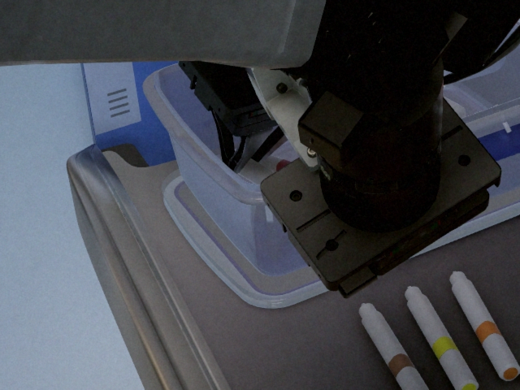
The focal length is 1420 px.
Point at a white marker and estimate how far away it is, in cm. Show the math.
Position in the image: (427, 318)
Endpoints: (430, 345), (449, 334)
Apparent size = √((449 - 430)² + (345 - 334)²) = 22 px
True size ≈ 1.3 cm
Depth = focal length × true size / apparent size = 1420 × 1.3 / 22 = 83.9 cm
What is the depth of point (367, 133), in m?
0.576
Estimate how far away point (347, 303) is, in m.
0.922
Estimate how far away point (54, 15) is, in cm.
42.8
